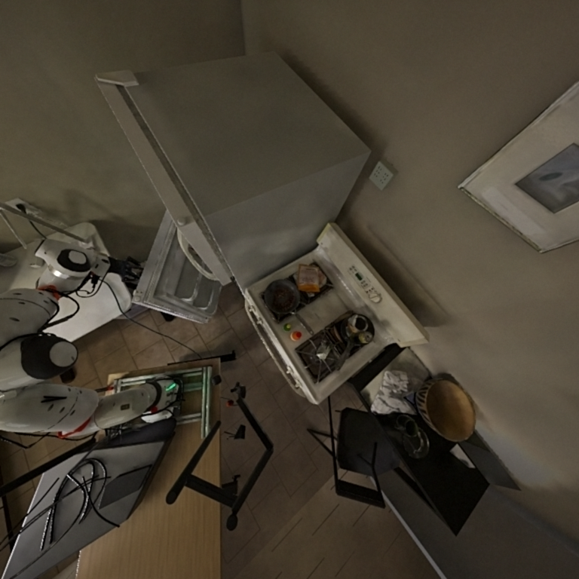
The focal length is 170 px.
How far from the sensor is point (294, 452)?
1.565m

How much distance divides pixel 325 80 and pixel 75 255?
1284 mm

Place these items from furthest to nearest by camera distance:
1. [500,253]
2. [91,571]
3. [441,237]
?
[91,571] > [441,237] > [500,253]

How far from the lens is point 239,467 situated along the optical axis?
1.488 metres

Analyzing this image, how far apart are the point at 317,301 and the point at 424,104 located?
901 mm

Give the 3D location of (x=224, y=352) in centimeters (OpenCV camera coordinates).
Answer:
(-67.5, 65.1, 175.5)

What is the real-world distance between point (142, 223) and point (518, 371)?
8.571 ft

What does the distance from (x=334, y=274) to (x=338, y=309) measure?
23.4 cm

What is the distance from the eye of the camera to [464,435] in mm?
955

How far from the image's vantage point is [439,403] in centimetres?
111.4

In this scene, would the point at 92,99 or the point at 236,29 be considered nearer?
the point at 92,99

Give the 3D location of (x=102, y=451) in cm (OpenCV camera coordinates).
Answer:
(-89.9, 77.9, 81.7)

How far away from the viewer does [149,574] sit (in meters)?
0.783

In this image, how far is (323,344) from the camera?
0.938 meters

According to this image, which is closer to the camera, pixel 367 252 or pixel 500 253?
pixel 500 253

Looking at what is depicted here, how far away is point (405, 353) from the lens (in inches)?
47.39

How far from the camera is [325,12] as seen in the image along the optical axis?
640 millimetres

